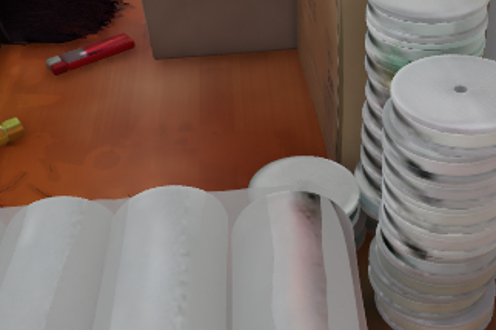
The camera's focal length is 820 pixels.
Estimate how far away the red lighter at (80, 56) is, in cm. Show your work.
Actual size ≈ 7.9 cm
Edges: (47, 68), (132, 39)
Apparent size = √((132 − 47)² + (68 − 39)²) = 90 px
Distance from the camera = focal length × actual size ÷ apparent size = 820 × 7.9 ÷ 90 = 72.0 cm
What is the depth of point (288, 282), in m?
0.387
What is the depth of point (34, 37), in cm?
75.0
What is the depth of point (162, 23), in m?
0.697
